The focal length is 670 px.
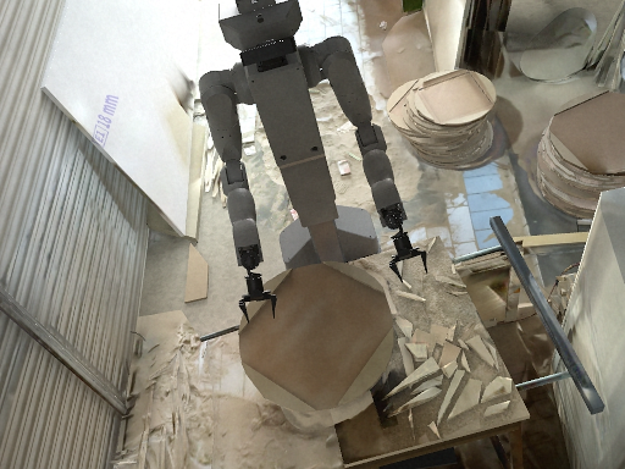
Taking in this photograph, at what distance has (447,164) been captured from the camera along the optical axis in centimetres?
391.4

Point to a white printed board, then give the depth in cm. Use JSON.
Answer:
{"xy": [121, 136], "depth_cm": 357.9}

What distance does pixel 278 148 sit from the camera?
94.57 inches

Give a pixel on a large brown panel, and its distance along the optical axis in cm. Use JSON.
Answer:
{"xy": [325, 347], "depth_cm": 246.3}

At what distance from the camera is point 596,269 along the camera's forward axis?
7.322ft

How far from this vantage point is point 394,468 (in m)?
2.600

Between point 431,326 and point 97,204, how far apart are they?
1916 millimetres

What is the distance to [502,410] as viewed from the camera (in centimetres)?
219.5

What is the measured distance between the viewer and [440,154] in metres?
3.875

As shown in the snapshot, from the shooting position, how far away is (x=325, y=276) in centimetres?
264.9

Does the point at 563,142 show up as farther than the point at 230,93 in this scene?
Yes

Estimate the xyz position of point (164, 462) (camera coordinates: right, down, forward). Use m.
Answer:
(-0.690, 1.060, 3.103)

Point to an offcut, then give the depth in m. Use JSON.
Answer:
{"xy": [453, 351], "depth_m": 2.357}

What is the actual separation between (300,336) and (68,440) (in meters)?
1.158

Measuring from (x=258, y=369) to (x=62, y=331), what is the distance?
0.994m

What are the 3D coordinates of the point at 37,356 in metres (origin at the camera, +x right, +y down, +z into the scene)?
(-1.110, 0.490, 2.689)

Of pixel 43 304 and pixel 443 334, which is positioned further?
pixel 43 304

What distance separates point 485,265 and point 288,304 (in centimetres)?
86.1

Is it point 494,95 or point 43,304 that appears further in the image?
point 494,95

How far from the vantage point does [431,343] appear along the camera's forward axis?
7.815ft
